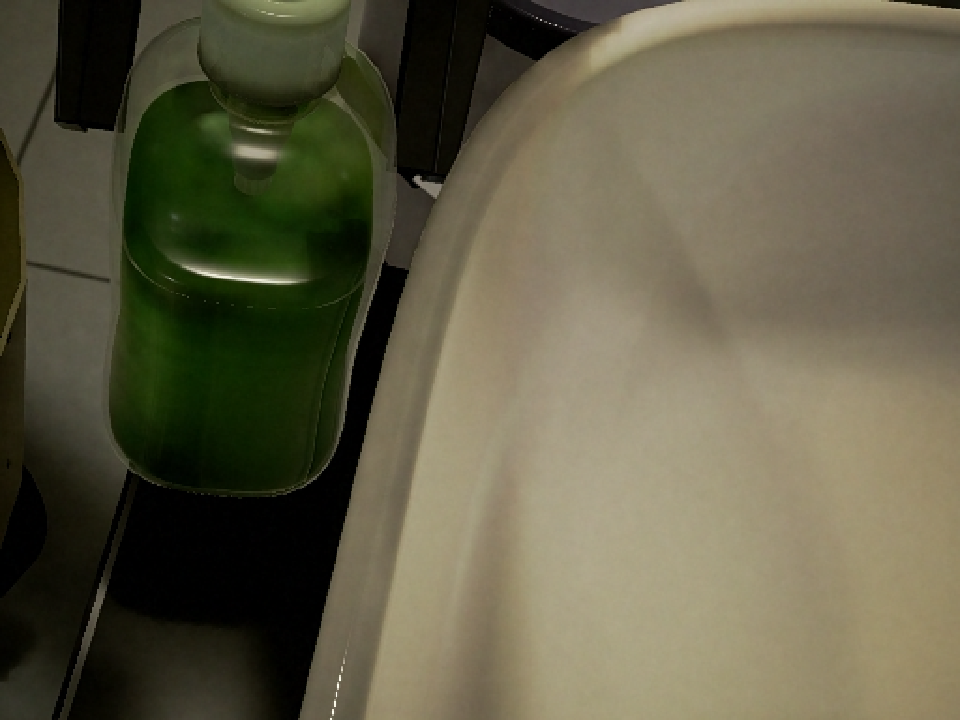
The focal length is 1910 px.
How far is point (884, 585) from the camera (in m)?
0.364
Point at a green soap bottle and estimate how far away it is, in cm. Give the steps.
Position in the image: (287, 233)
Endpoints: (108, 242), (377, 281)
Span in pixels = √((377 - 108)² + (281 - 242)²) = 272 px
Physical span ≈ 5.2 cm
Depth = focal length × physical span / span in pixels = 1910 × 5.2 / 272 = 36.5 cm
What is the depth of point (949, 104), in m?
0.357
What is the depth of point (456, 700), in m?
0.299
